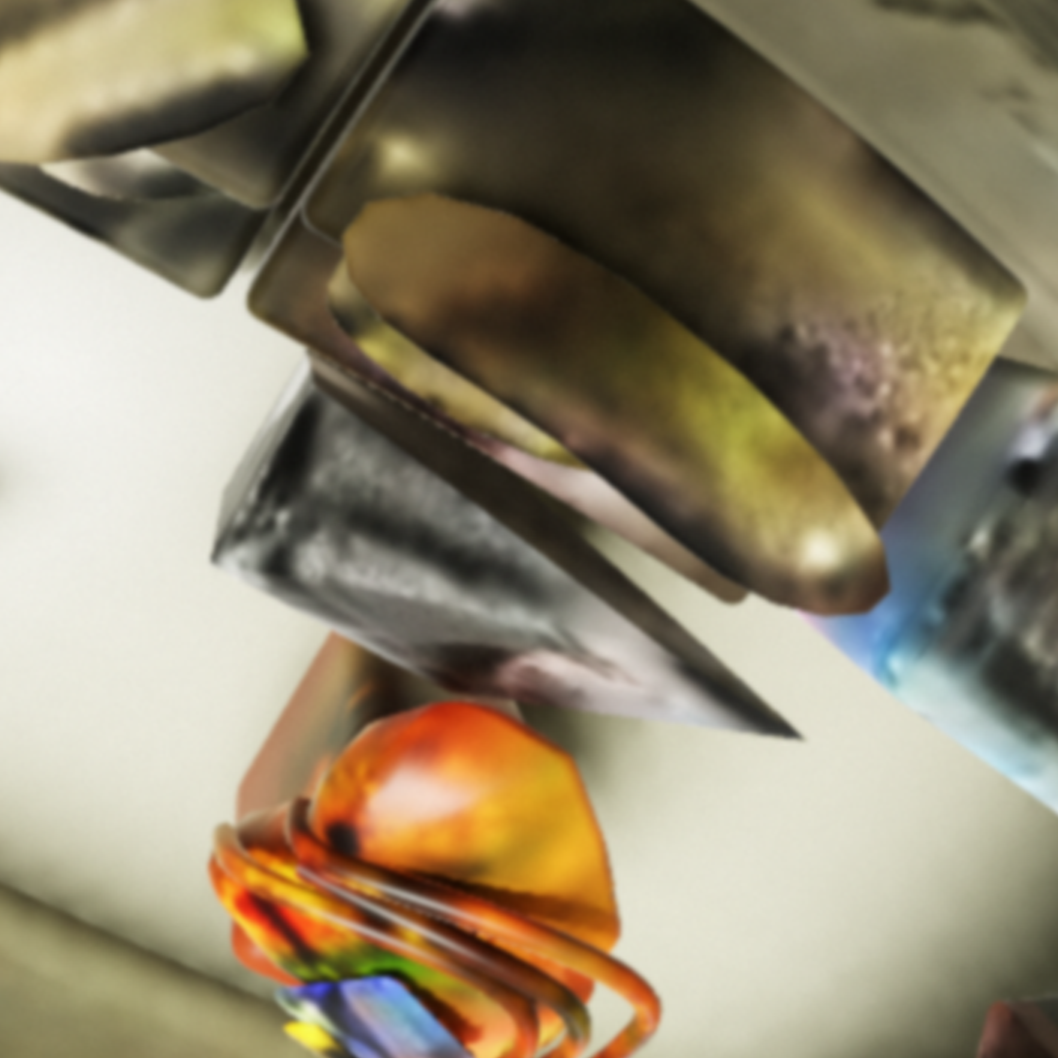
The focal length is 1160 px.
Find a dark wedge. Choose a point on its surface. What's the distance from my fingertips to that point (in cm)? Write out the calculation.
Where the fingertips would meet: at (402, 1047), depth ≈ 8.9 cm
Dark wedge: at (348, 532), depth ≈ 22.3 cm
Forward = object depth − fingertip depth = 22.3 − 8.9 = 13.4 cm
Right of the fingertips ≈ -1.7 cm
Down from the fingertips ≈ -5.8 cm
Distance = √(forward² + right² + down²) = √(13.4² + (-1.7)² + (-5.8)²) = 14.7 cm
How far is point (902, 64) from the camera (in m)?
0.205
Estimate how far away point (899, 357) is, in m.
0.197
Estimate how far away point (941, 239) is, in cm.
18.9
